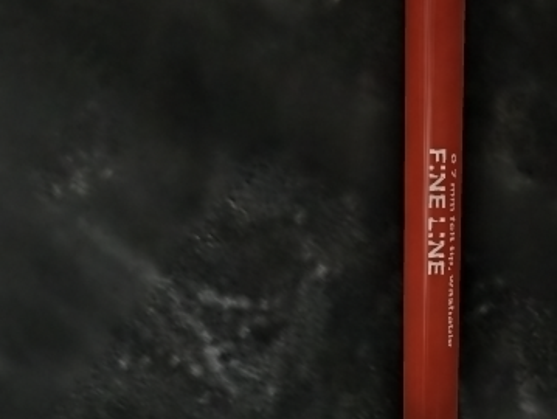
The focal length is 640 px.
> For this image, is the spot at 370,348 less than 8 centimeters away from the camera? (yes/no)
No
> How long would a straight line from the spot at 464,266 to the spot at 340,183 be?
3.4 centimeters
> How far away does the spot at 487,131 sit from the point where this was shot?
13.9 centimeters
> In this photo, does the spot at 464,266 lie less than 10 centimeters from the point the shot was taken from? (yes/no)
No
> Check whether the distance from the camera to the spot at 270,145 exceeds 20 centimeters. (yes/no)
No
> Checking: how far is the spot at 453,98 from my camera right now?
12.7 centimeters
